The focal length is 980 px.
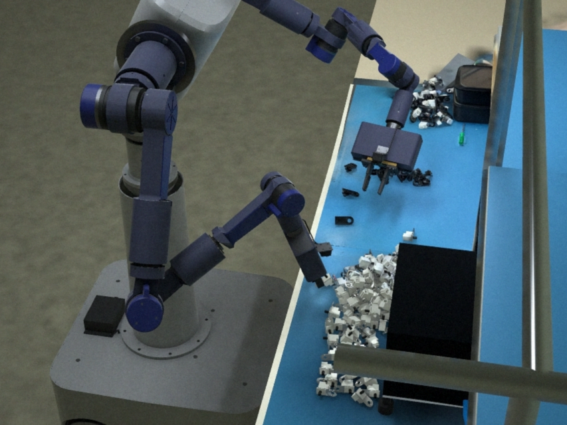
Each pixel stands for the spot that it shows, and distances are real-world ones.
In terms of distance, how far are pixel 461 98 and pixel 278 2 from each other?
1.862 feet

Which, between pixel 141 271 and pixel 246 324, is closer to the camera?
pixel 141 271

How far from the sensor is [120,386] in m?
2.565

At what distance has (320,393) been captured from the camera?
1.897m

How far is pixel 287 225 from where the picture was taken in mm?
2016

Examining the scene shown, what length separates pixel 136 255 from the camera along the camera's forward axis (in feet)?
5.981

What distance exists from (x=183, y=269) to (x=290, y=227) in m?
0.253

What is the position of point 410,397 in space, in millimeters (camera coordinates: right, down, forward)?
(233, 340, 1808)

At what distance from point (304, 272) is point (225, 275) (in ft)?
2.998

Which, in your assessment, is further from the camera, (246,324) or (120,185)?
(246,324)

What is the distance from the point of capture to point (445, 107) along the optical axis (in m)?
2.727

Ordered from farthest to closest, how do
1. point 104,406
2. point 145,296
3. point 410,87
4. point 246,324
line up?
point 246,324 → point 104,406 → point 410,87 → point 145,296

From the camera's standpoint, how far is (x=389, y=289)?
209.0 centimetres

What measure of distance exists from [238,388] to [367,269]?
2.060ft

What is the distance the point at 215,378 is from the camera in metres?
2.586

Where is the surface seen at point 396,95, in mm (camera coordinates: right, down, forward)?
(271, -281, 2358)

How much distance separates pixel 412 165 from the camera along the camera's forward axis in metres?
2.300
